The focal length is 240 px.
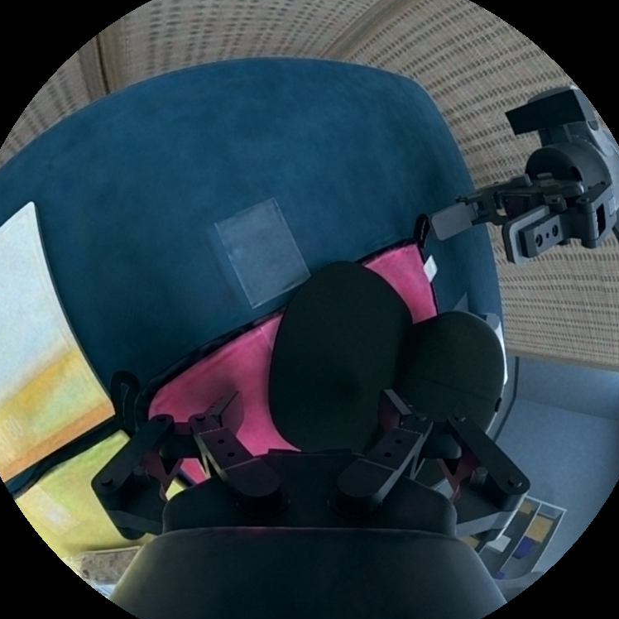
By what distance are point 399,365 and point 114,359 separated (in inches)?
8.27

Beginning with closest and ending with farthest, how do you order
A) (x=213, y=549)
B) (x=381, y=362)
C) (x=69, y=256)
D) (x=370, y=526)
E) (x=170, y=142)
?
(x=213, y=549), (x=370, y=526), (x=69, y=256), (x=170, y=142), (x=381, y=362)

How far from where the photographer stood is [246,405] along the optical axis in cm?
14.8

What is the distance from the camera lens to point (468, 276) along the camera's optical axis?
297mm

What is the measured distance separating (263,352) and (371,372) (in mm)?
81

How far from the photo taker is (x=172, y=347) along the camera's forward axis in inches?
4.98

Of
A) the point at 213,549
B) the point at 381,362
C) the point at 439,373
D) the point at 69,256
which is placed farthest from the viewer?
the point at 381,362

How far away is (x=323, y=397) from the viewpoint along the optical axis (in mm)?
156

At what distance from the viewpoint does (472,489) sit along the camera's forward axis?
0.050 meters

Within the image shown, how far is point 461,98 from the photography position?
0.254m

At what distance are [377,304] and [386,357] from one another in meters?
0.043

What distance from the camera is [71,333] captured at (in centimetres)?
8.9

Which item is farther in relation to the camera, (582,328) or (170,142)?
(582,328)

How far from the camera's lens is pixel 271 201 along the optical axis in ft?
0.498

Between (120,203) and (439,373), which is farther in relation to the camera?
(439,373)

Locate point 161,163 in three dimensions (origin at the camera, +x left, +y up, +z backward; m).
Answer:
(0.093, 0.092, -0.113)

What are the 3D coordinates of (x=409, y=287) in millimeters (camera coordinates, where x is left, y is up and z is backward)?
(-96, 21, -220)

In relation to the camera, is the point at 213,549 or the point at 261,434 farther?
the point at 261,434

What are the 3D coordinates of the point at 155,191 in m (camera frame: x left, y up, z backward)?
(0.093, 0.072, -0.114)

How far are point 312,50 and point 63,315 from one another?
57.5cm

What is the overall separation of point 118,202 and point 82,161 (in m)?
0.047

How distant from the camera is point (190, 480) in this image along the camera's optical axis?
5.00 inches

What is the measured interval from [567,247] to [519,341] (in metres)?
0.373
